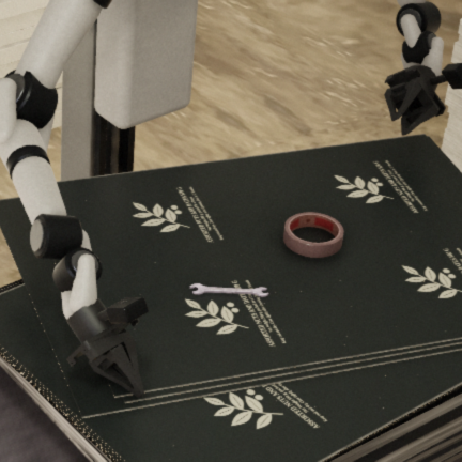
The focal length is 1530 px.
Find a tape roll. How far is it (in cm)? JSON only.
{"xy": [314, 220], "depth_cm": 249.7}
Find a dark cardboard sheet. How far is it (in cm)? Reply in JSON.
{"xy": [41, 282], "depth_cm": 235.5}
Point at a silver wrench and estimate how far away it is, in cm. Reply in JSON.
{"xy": [230, 290], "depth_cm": 234.6}
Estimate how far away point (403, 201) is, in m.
2.578
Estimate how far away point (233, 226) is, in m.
2.497
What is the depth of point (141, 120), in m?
2.706
